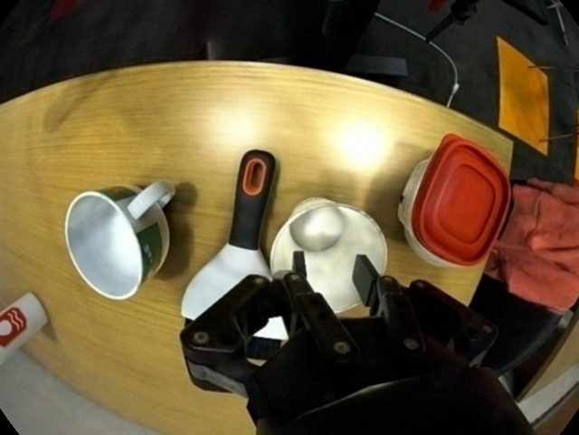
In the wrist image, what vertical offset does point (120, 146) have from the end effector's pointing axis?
Approximately 10.2cm up.

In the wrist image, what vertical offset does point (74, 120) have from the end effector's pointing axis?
Approximately 15.7cm up.

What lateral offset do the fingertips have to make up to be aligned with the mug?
Estimate: 24.2cm to the left.

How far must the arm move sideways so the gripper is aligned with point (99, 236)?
27.7cm to the left to line up with point (99, 236).

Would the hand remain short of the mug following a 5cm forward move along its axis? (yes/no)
yes

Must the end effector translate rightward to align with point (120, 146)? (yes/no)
no

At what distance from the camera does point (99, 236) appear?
Point (99, 236) sits about 24.5cm away.

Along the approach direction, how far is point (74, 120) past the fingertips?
Point (74, 120): 10.9cm.

